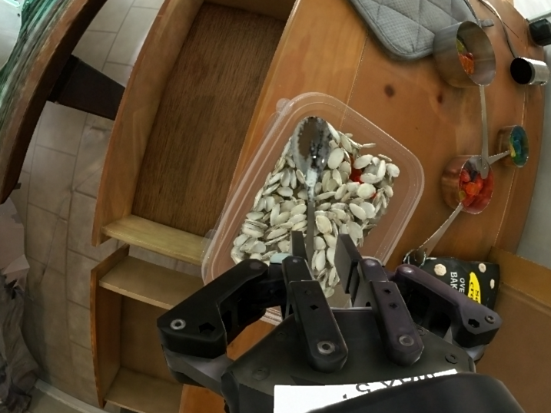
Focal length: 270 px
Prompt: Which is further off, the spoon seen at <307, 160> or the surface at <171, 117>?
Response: the surface at <171, 117>

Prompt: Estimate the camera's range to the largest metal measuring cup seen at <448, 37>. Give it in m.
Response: 0.216 m

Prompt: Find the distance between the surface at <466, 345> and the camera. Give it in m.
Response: 0.072 m

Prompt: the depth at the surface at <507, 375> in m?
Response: 0.210 m

